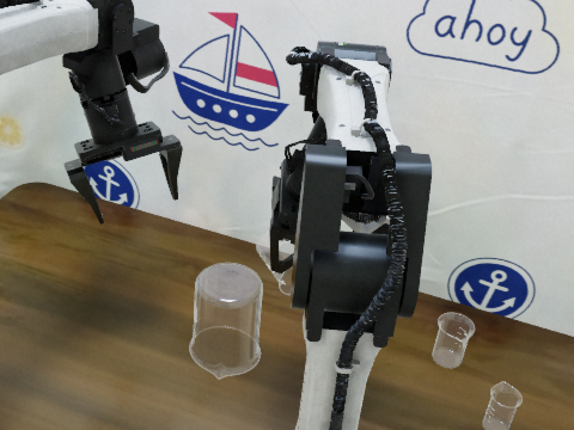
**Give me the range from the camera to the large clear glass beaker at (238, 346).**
~1004 mm

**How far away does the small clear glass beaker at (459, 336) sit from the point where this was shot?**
~1084 mm

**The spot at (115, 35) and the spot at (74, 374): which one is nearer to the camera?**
the spot at (115, 35)

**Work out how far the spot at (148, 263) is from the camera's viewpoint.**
~1204 mm

